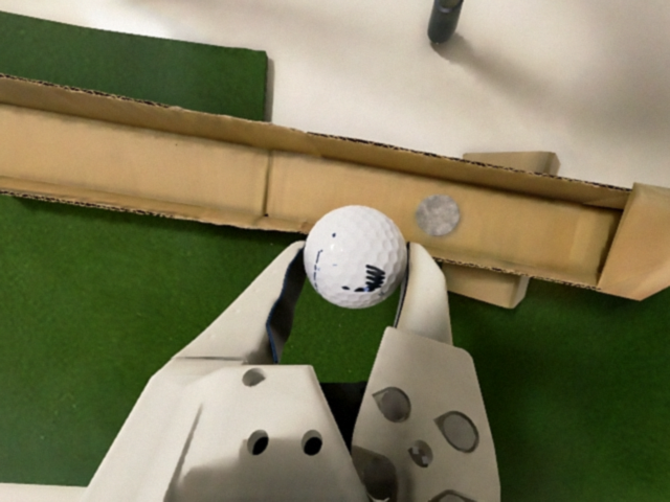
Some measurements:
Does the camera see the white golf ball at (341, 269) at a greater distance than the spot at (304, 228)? No.
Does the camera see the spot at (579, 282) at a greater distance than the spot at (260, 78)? No.
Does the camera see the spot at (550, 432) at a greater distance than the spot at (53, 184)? Yes.
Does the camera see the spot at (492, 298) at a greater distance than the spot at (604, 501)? No.
